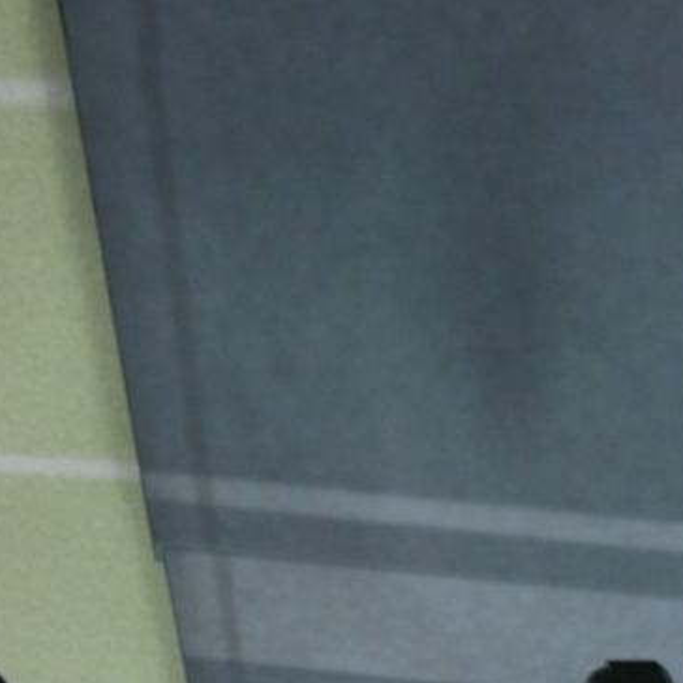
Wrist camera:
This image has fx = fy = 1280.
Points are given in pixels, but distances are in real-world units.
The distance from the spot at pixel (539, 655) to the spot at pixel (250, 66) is 8 centimetres.
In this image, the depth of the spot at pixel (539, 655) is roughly 15 centimetres.
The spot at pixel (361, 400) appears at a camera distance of 13 centimetres.
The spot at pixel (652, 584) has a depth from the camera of 14 centimetres.
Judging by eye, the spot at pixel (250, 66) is 11 centimetres from the camera.
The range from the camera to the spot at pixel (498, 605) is 14 centimetres.
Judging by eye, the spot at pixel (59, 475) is 15 centimetres from the camera.
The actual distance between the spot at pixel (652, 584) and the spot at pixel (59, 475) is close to 7 centimetres.
